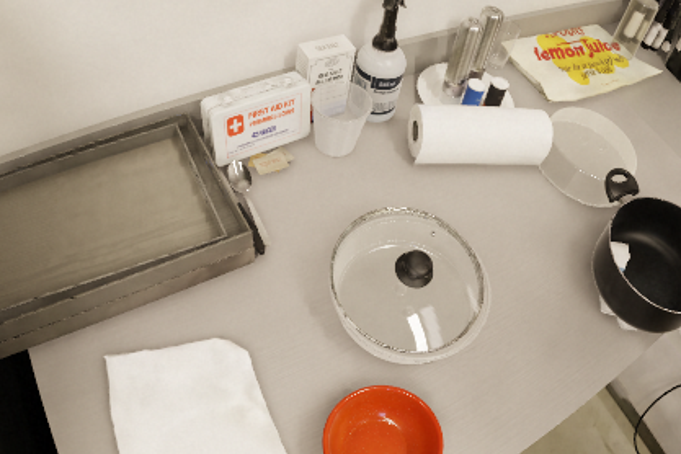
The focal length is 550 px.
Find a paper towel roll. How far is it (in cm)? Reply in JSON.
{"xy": [485, 126], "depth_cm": 100.5}
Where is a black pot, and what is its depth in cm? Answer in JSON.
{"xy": [676, 265], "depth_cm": 90.1}
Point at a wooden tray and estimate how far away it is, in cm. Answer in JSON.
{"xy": [218, 186], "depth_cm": 93.0}
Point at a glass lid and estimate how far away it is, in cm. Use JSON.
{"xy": [418, 280], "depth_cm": 78.7}
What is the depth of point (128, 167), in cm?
93.7
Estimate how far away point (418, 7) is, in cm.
110.9
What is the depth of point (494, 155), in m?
1.037
